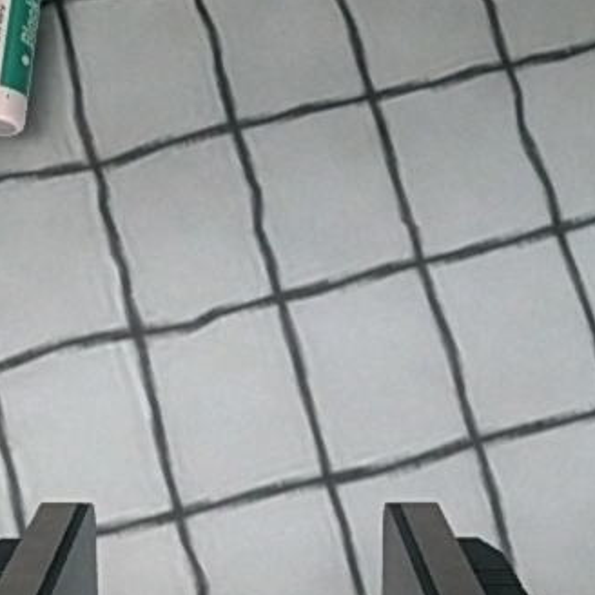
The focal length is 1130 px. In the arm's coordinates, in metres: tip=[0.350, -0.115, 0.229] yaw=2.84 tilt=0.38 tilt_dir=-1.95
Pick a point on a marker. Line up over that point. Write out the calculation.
Marker: pixel (9, 20)
Spot straight below the gripper: (226, 561)
Error right in the picture ≈ -0.056 m
Error up in the picture ≈ 0.136 m
Picture right, in the arm's axes = (cos(yaw), sin(yaw)) = (cos(2.84), sin(2.84)) = (-0.955, 0.297)
Picture up, in the arm's axes = (-sin(yaw), cos(yaw)) = (-0.297, -0.955)
Move = error right · picture right + error up · picture up = -0.056 · (-0.955, 0.297) + 0.136 · (-0.297, -0.955) = (0.013, -0.147) m
Target = tip + move = (0.350, -0.115) + (0.013, -0.147) = (0.363, -0.262) m
Length of the move = √(0.013² + (-0.147)²) = 0.148 m
Lined up to begin with (within 0.02 m)? 0.148 ≥ 0.02, so no
